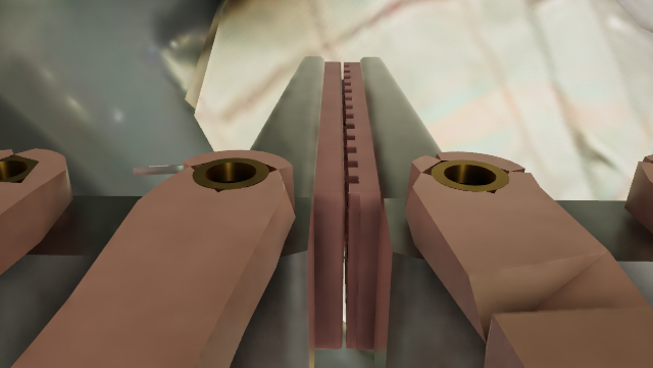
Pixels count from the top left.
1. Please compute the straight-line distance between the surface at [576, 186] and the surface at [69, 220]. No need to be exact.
6 inches
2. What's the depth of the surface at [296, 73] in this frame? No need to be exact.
4 inches
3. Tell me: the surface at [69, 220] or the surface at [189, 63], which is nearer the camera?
the surface at [69, 220]
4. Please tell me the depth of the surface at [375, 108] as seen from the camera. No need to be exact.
3 inches
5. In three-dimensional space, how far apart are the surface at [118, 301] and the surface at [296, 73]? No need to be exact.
3 inches
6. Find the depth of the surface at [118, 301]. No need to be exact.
1 inch
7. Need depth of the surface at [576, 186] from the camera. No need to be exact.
7 inches
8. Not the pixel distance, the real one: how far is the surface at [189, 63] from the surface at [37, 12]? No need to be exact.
2 inches
